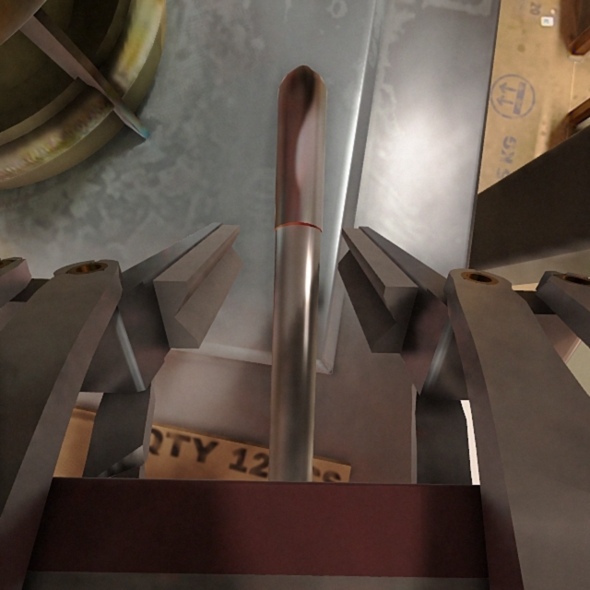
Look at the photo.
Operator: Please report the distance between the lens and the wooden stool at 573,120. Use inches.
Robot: 37.9
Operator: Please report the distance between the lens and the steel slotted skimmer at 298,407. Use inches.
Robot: 3.8
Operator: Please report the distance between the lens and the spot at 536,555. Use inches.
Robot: 0.5
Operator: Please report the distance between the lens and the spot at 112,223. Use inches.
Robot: 5.8
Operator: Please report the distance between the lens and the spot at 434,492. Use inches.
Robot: 0.8
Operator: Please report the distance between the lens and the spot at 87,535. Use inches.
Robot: 0.7
